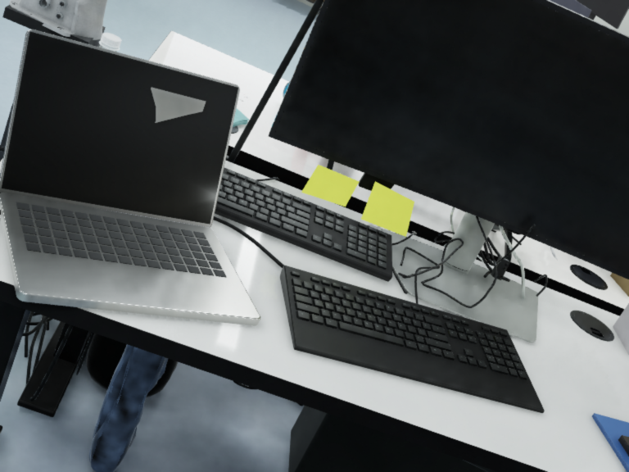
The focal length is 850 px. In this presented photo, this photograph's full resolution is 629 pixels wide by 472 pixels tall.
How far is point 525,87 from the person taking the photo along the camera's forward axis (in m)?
1.33

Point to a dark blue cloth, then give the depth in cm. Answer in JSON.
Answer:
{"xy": [124, 412], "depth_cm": 180.3}

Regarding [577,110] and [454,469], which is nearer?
[577,110]

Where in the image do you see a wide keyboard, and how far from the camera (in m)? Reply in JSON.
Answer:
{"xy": [435, 353], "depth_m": 1.221}

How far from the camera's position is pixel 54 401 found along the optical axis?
6.385 feet

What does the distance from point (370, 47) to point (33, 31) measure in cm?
48.7

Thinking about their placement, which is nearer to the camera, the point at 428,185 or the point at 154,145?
the point at 154,145

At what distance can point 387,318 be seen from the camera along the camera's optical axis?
1247 millimetres

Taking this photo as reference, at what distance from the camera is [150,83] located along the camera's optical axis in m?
1.20

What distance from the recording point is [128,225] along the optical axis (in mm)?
1173

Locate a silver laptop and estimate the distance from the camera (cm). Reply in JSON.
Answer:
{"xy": [115, 176], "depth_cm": 119.1}

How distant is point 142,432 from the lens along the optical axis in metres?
2.02

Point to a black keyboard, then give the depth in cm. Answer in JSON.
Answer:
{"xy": [376, 250], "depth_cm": 142.7}

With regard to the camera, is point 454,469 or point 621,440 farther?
point 454,469

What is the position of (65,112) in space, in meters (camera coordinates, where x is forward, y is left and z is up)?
(1.141, 0.335, 0.166)

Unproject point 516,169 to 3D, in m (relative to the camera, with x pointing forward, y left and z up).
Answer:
(1.388, -0.330, 0.109)

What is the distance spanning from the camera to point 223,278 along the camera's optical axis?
115.9 cm

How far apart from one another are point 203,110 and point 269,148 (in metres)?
0.48

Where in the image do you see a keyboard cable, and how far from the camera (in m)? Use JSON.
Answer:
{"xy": [233, 226], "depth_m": 1.323}

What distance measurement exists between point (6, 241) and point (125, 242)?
0.519 ft

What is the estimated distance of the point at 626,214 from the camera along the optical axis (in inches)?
55.64

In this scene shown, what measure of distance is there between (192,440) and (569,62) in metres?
1.28

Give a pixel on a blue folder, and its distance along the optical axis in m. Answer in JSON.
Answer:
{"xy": [604, 424], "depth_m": 1.265}
